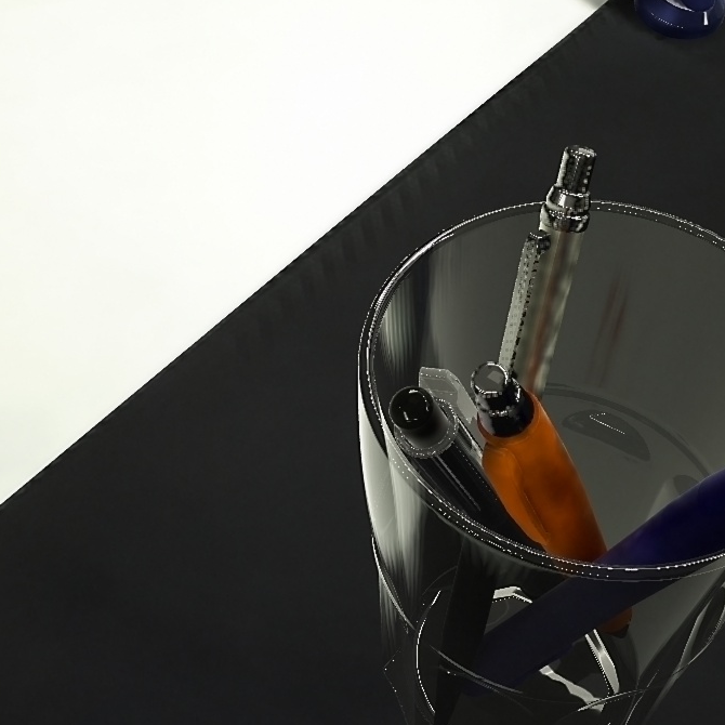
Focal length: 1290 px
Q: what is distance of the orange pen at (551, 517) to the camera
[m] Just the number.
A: 0.216
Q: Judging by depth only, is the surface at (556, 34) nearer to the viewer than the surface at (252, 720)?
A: No
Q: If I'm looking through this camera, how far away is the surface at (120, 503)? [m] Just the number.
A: 0.332
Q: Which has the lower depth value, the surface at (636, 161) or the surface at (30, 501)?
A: surface at (30, 501)
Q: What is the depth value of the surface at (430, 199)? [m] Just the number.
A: 0.391
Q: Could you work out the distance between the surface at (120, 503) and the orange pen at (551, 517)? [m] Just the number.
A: 0.150
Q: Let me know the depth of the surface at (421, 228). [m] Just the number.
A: 0.384
